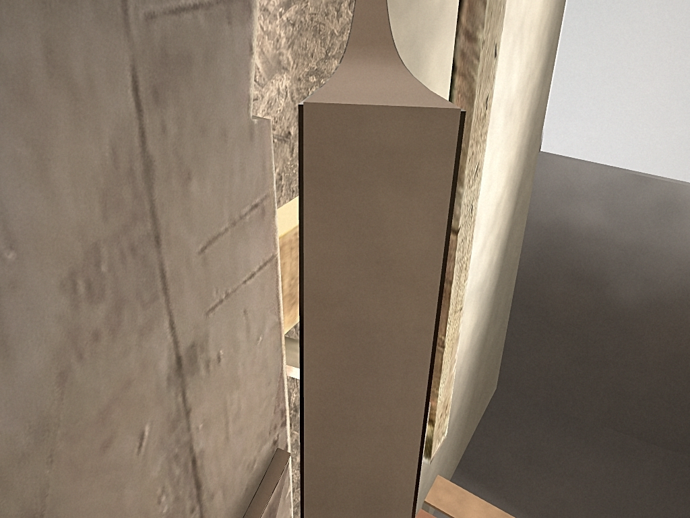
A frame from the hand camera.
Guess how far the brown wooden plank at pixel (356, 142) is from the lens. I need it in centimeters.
Close to 3.7 centimeters.

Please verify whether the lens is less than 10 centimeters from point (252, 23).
no

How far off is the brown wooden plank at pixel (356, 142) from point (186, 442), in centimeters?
~27.4 centimeters

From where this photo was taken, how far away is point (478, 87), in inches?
Somewhere near 21.3 inches.

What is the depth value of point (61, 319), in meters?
Looks like 0.204 meters.

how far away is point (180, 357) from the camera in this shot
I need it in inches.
I'd say 10.5 inches.

